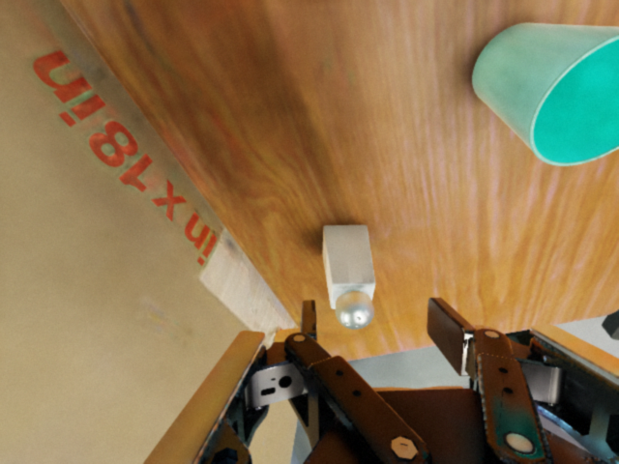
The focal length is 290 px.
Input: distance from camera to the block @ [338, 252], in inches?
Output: 8.3 in
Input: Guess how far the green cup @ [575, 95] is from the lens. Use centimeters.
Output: 14.0 cm
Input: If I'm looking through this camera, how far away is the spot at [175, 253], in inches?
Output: 8.5 in
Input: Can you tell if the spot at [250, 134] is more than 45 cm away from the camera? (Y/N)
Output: N
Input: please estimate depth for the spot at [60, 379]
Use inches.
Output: 5.6 in
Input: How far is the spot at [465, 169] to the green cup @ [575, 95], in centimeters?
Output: 6.9 cm
